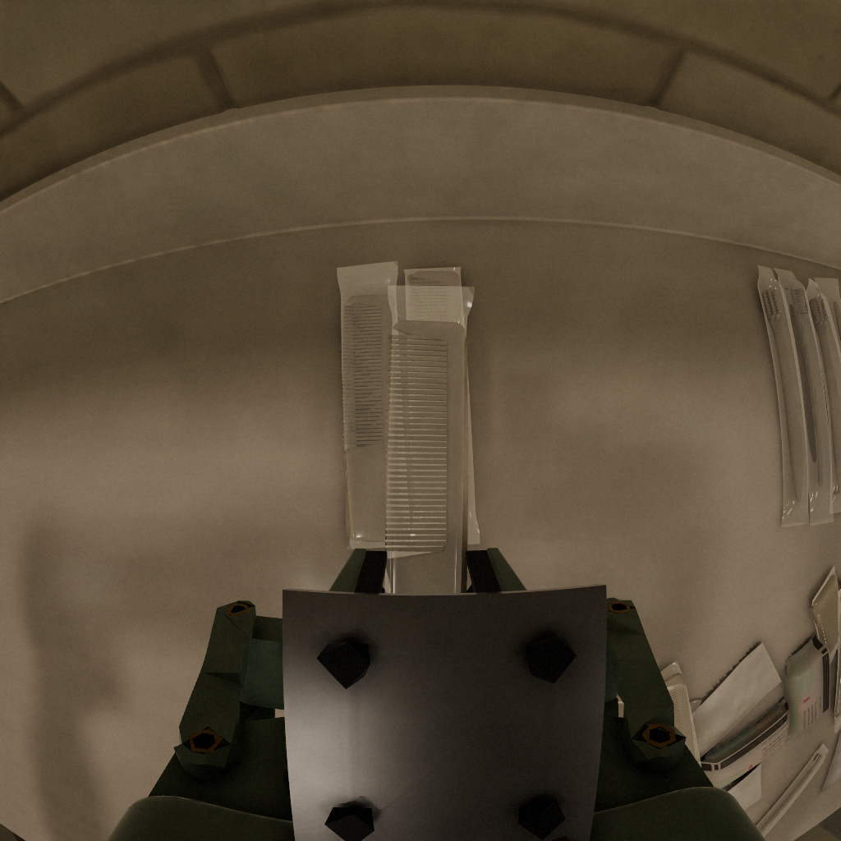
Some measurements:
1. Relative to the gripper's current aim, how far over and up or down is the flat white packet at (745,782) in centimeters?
Go 25.2 cm right and 22.8 cm down.
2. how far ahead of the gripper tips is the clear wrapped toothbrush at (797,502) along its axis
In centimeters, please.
That'd be 6.3 cm.
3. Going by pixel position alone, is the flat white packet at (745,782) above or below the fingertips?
The flat white packet at (745,782) appears below the fingertips in the camera image.
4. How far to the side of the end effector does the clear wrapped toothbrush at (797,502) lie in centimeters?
Looks like 25.8 cm right.
